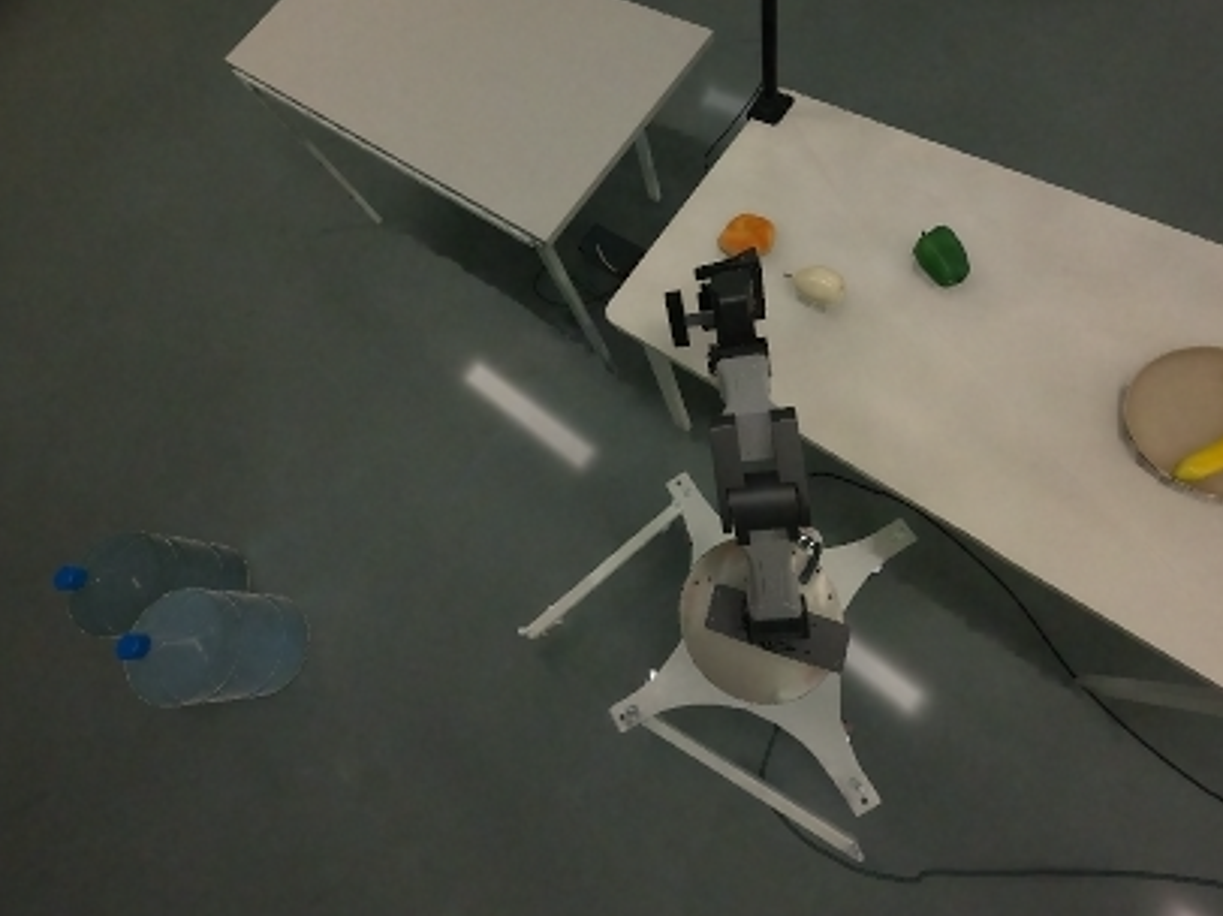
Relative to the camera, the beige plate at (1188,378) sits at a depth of 95.5 cm.
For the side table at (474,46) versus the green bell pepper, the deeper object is the side table.
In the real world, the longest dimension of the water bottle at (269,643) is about 48.1 cm.
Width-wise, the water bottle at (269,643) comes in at 28.9 cm.
